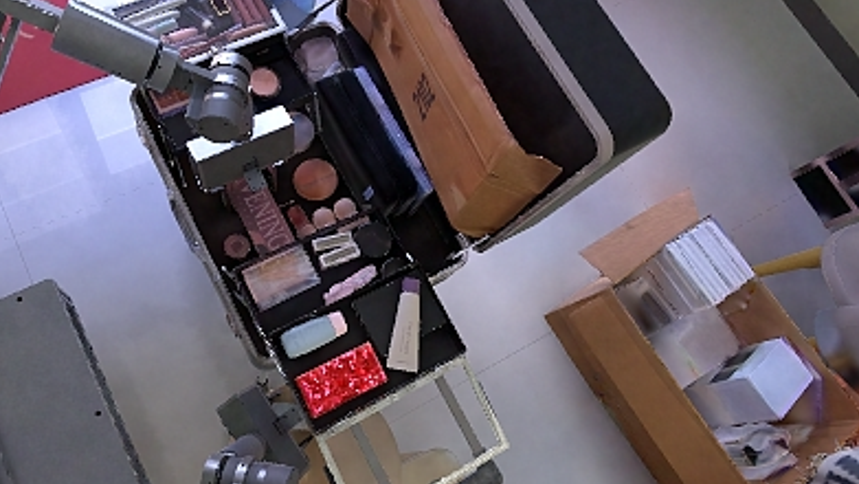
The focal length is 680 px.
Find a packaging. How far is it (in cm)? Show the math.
Position in the image: (673, 280)
Edge pixels: (663, 250), (704, 309)
Size in pixels = sqrt((704 - 663)**2 + (309 - 250)**2) = 72 px
Real size ~ 15.4 cm
Depth = focal length * real size / size in pixels = 680 * 15.4 / 72 = 145.4 cm
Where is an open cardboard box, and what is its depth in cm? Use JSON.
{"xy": [701, 460], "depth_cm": 147.1}
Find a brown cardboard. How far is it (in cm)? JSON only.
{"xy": [506, 179], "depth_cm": 93.5}
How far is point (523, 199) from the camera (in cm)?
97.1
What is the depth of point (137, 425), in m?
1.54
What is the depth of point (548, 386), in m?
1.75
